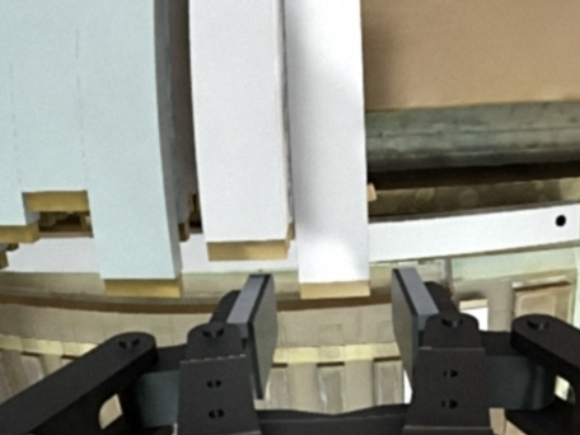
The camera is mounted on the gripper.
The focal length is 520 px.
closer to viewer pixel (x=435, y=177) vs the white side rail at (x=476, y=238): white side rail at (x=476, y=238)
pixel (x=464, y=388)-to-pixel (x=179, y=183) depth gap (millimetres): 77
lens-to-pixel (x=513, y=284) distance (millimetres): 388
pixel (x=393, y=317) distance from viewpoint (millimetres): 153
